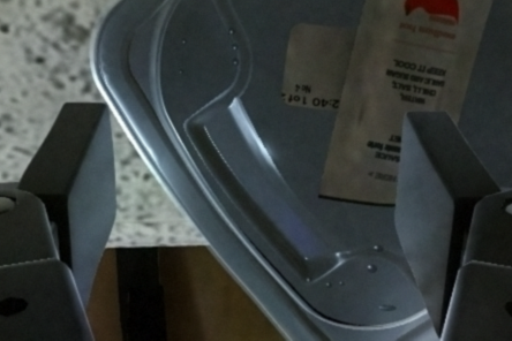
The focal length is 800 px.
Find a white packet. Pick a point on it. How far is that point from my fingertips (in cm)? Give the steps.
Where the fingertips would meet: pixel (259, 155), depth ≈ 14.5 cm
White packet: pixel (391, 59), depth ≈ 24.0 cm
Forward = object depth − fingertip depth = 24.0 − 14.5 = 9.5 cm
Right of the fingertips ≈ 4.1 cm
Down from the fingertips ≈ -2.6 cm
Straight-line distance = √(forward² + right² + down²) = √(9.5² + 4.1² + (-2.6)²) = 10.7 cm
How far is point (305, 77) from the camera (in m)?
0.244
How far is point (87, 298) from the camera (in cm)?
11.9
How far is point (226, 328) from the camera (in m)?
1.268
